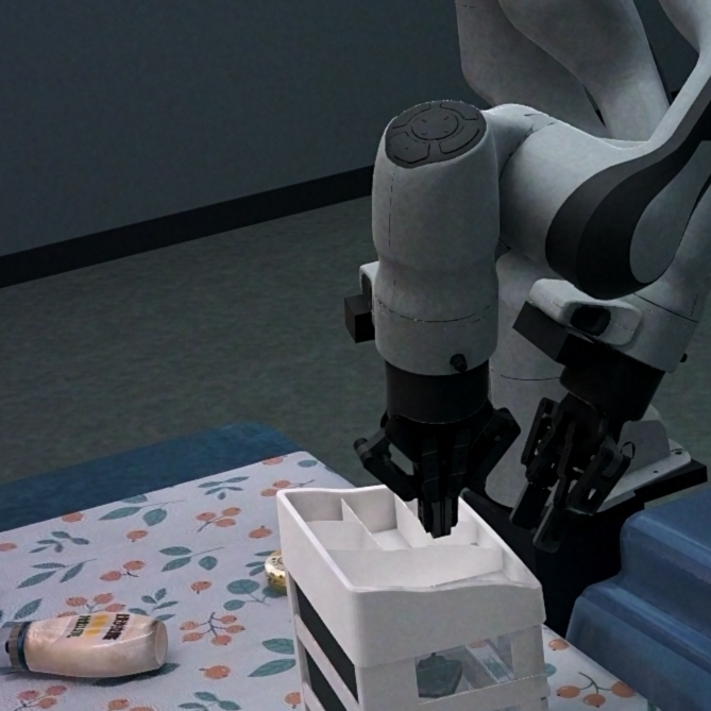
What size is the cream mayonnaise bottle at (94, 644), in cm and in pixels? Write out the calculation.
Actual span ≈ 13.4 cm
Edge pixels: (23, 644), (167, 644)
Span in the image = 167 - 23 = 144 px
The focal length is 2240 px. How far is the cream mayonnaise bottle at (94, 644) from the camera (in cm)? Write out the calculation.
Distance from the camera = focal length × actual span / span in the image = 2240 × 13.4 / 144 = 208.4 cm
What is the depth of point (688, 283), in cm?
176.0
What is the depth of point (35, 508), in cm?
248.6
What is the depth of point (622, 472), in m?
1.76
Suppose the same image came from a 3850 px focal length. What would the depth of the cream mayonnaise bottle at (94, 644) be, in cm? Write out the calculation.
Distance from the camera = focal length × actual span / span in the image = 3850 × 13.4 / 144 = 358.3 cm
